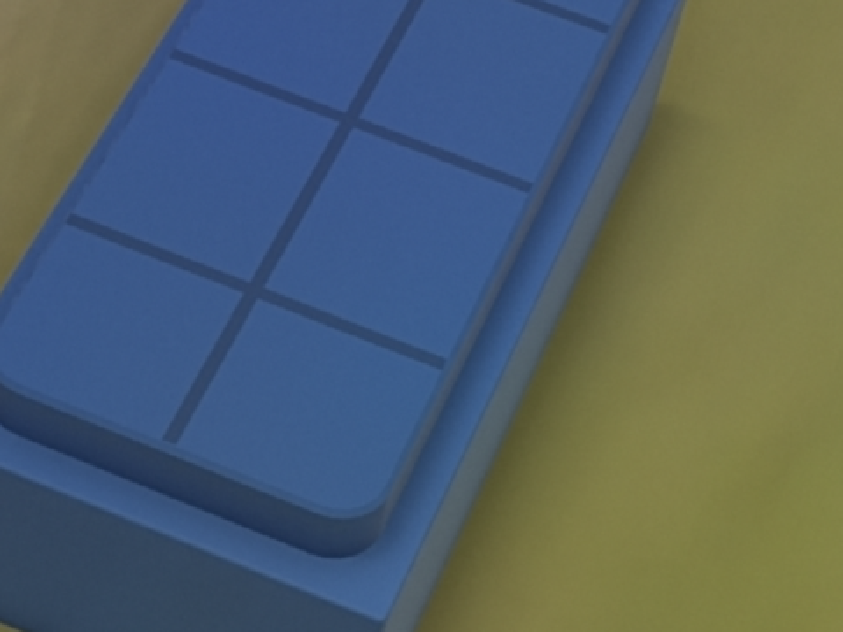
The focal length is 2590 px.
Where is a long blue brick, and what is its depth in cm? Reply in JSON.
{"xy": [202, 346], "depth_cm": 16.0}
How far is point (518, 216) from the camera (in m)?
0.17
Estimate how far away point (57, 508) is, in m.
0.16
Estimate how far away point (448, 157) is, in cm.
17.1
